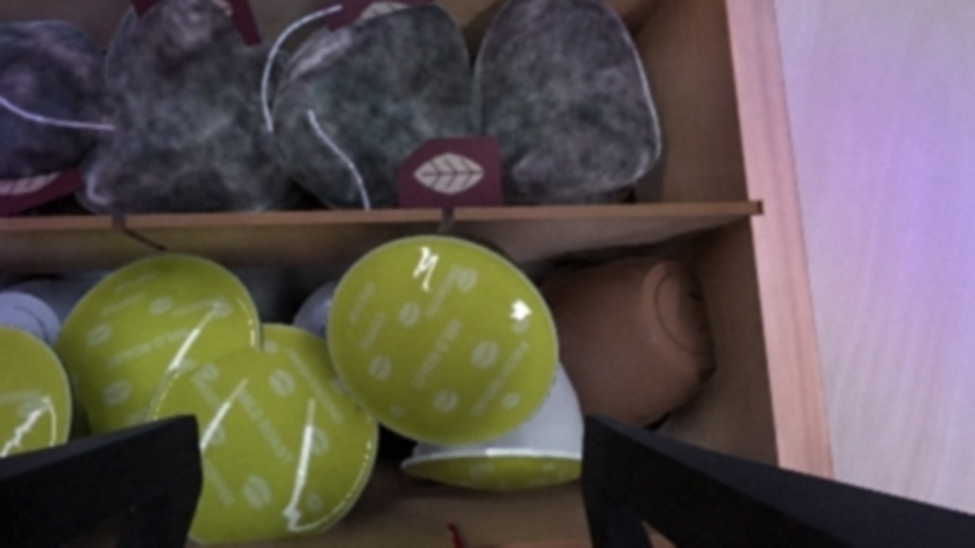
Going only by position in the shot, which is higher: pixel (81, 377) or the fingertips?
pixel (81, 377)
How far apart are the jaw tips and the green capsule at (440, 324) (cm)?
3.5
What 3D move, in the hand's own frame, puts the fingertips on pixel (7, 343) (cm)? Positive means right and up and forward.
[-8.8, +0.4, +3.6]
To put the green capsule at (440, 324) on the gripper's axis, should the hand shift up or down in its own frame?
up
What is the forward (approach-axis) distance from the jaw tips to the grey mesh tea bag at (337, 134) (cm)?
5.7
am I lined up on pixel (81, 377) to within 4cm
no
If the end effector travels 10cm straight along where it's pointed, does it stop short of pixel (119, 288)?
no
